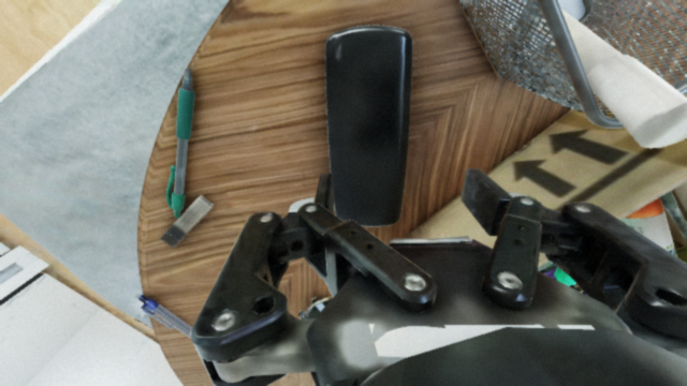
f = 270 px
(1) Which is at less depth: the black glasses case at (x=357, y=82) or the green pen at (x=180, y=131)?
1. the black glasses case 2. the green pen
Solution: 1
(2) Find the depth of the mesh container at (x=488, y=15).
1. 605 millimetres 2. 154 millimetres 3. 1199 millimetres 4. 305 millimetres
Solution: 2
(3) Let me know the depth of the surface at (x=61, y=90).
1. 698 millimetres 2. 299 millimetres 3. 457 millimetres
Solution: 1
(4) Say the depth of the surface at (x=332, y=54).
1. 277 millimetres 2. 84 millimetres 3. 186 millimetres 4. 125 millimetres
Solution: 3
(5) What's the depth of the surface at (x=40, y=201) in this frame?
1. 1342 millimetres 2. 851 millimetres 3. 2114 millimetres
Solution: 2
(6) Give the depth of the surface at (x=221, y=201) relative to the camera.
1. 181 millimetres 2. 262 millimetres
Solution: 2
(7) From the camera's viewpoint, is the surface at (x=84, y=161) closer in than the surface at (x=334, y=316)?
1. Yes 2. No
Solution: 2
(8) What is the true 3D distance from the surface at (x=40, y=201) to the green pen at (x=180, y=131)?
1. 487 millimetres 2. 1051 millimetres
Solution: 2
